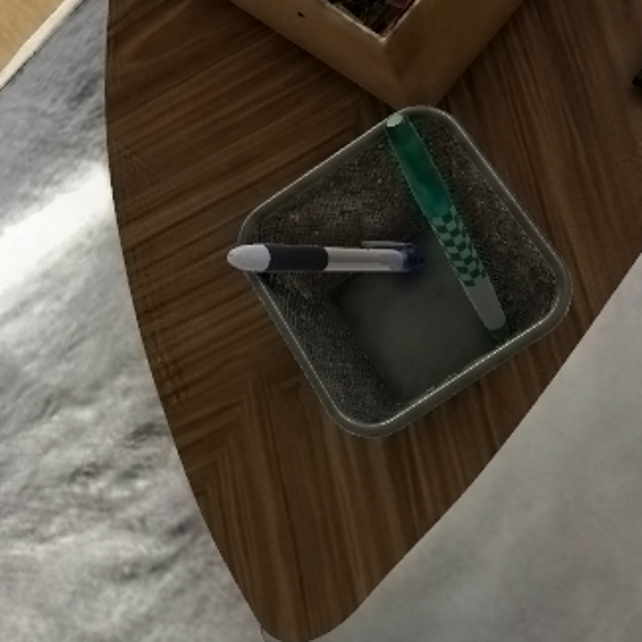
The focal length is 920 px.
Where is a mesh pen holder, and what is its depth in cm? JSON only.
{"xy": [421, 354], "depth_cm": 43.7}
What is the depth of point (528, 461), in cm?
71.9
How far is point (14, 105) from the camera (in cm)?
113.4
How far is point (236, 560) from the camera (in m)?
0.44
